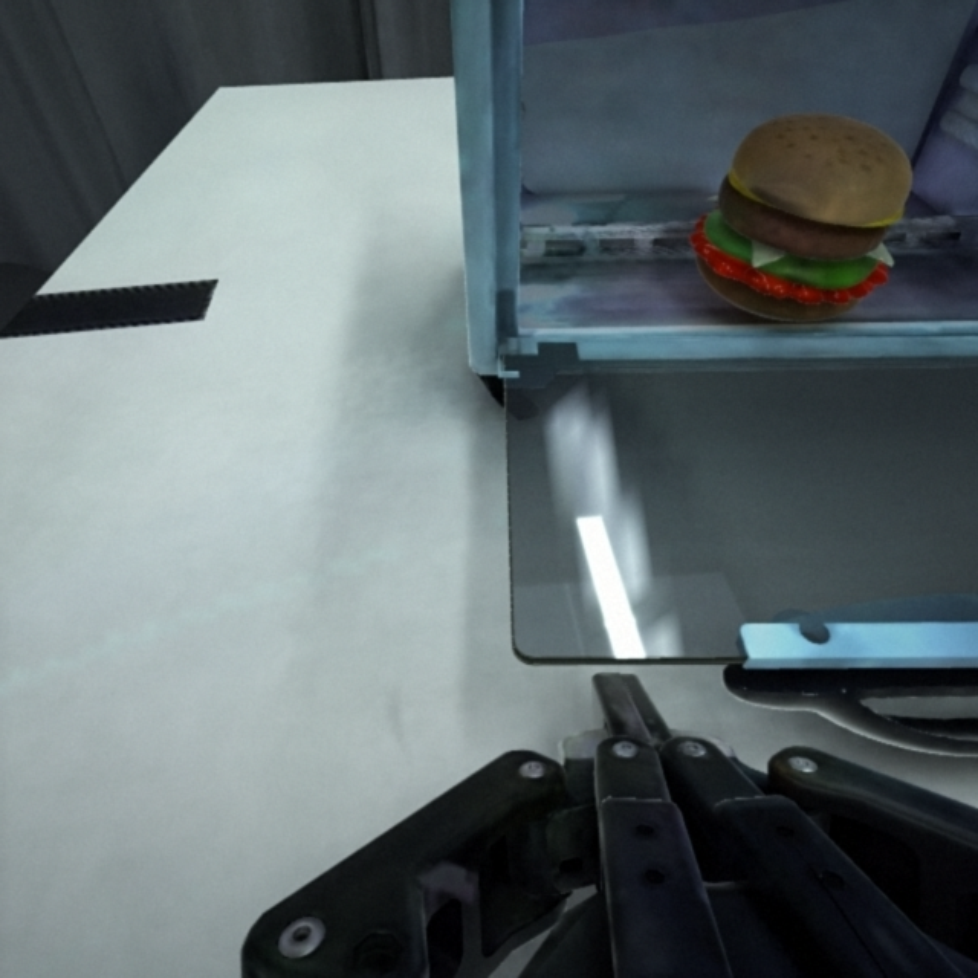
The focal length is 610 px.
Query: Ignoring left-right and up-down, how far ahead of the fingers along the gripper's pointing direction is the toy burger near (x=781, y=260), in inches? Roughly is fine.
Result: 4 inches
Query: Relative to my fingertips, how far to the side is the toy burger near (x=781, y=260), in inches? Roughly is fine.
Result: right 3 inches
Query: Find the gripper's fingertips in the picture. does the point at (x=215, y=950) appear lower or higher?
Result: lower
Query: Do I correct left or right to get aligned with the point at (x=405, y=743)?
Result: left
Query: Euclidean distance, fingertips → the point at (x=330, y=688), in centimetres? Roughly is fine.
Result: 9 centimetres
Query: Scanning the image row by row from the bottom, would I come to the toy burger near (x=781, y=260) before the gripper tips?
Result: no
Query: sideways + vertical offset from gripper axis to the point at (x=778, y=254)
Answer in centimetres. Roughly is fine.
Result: right 8 centimetres, then up 14 centimetres
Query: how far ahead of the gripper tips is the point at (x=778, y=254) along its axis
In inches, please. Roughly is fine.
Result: 4 inches
